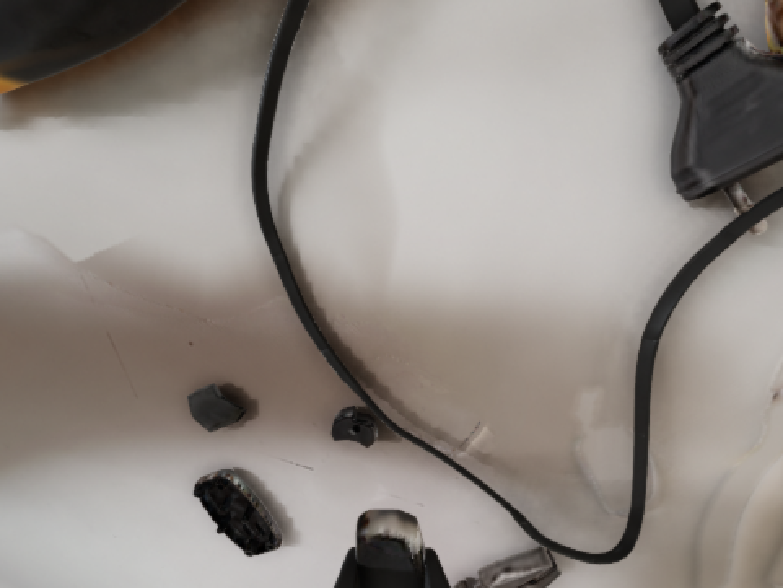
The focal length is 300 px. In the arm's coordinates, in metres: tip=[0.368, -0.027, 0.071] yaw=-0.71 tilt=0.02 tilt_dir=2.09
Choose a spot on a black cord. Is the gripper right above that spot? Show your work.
Black cord: pixel (661, 315)
Spot straight below the gripper: (391, 459)
Error right in the picture ≈ 0.085 m
Error up in the picture ≈ 0.071 m
Picture right, in the arm's axes = (cos(yaw), sin(yaw)) = (cos(-0.71), sin(-0.71)) = (0.758, -0.652)
Picture up, in the arm's axes = (-sin(yaw), cos(yaw)) = (0.652, 0.758)
Move = error right * picture right + error up * picture up = 0.085 * (0.758, -0.652) + 0.071 * (0.652, 0.758) = (0.111, -0.002) m
Target = tip + move = (0.368, -0.027) + (0.111, -0.002) = (0.479, -0.029) m
Length of the move = sqrt(0.111^2 + (-0.002)^2) = 0.111 m
Lined up (within 0.02 m)? 0.111 >= 0.02, so no
